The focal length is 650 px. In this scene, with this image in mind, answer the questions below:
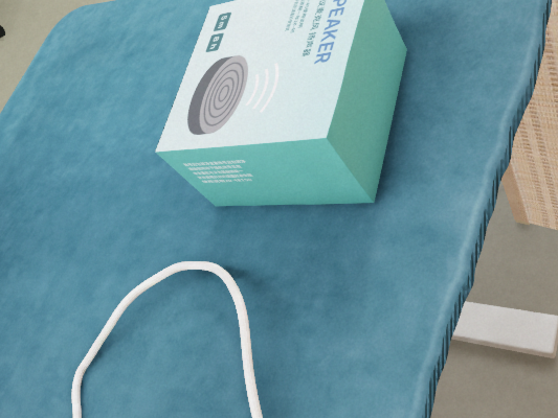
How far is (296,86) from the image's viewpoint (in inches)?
19.71

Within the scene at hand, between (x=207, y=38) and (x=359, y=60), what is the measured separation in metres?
0.157

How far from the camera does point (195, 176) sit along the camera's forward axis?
568 millimetres

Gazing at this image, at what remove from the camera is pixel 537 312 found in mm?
1141

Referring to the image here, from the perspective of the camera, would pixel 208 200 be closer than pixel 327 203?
No

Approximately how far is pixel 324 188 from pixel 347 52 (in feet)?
0.358

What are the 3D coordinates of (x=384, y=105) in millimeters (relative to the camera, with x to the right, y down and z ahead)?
(89, -88, 550)

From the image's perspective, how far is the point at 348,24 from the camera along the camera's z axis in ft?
1.660

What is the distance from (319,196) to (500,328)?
0.744 metres

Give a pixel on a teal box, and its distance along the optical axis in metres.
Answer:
(334, 102), 0.472 metres

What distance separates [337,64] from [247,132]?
0.279 feet

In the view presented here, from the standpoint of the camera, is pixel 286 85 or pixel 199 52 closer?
pixel 286 85

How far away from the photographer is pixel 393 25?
0.568 m

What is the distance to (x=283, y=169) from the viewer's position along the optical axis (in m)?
0.517

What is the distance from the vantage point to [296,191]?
0.547m

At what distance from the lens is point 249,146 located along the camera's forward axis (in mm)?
498

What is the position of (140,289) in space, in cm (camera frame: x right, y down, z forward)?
(-12.0, 7.1, 57.0)

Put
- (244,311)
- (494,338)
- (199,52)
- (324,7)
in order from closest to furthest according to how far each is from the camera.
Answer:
(244,311) → (324,7) → (199,52) → (494,338)
